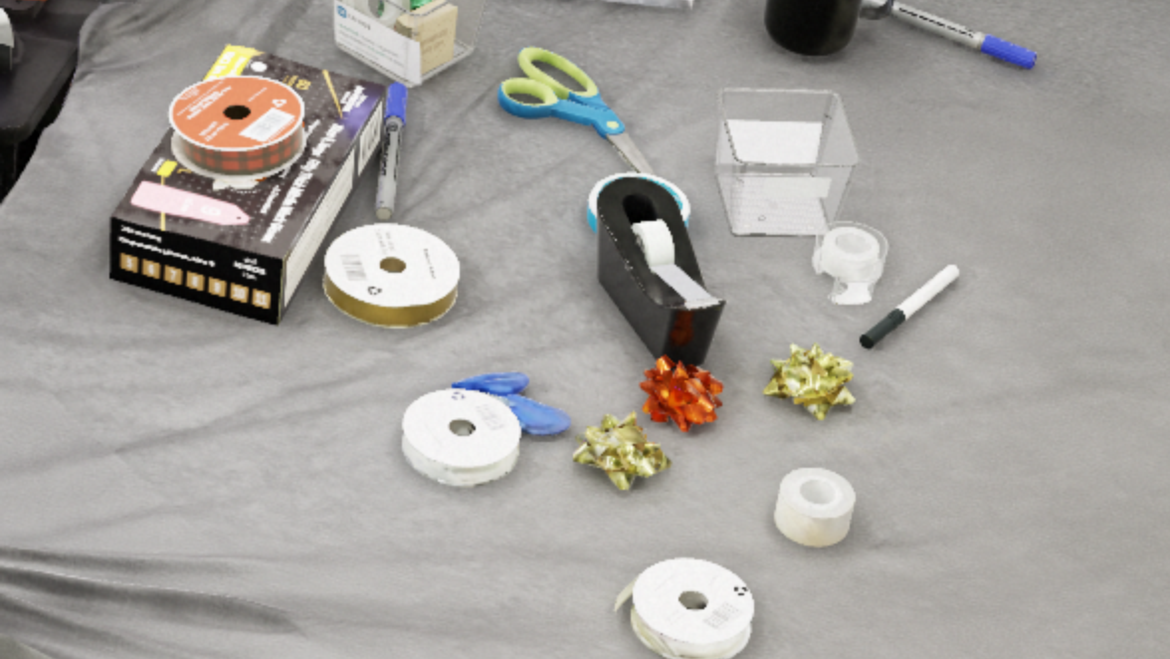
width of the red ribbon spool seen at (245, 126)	0.09 meters
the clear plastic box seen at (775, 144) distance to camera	2.56 meters
